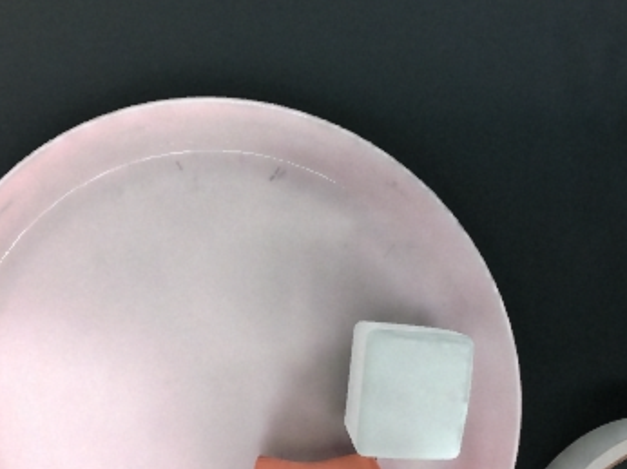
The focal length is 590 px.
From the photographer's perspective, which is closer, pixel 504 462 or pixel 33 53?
pixel 504 462

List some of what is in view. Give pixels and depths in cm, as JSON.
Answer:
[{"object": "white cube", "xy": [390, 375], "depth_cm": 13.9}]

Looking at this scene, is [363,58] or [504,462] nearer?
[504,462]

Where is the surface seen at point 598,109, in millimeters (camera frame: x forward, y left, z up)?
(189, -102, 45)

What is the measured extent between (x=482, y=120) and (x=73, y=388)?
0.158m

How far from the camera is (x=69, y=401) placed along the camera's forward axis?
169 mm

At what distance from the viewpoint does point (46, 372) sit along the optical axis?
16.9 centimetres

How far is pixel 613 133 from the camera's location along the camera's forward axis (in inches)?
7.42

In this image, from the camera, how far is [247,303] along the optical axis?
6.86 inches

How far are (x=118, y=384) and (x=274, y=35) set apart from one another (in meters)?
0.123

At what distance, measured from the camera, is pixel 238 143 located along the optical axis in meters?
0.176

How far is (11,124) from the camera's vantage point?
18.0 cm

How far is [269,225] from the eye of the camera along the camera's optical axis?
177 mm

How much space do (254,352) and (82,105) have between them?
0.098 meters

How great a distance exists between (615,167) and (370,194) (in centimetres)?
9.0

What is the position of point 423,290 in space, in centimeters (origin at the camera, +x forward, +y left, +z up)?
(17.7, -3.4, -1.7)

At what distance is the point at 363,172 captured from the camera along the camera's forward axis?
0.172 m
